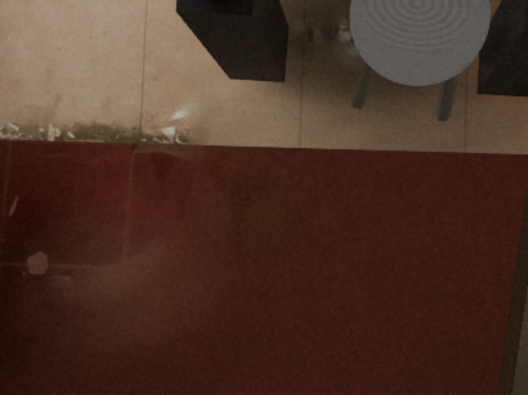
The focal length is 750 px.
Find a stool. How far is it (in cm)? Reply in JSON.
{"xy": [448, 30], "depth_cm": 142.0}
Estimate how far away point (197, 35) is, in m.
1.50
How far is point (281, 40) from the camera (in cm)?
175.9
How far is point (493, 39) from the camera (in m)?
1.64
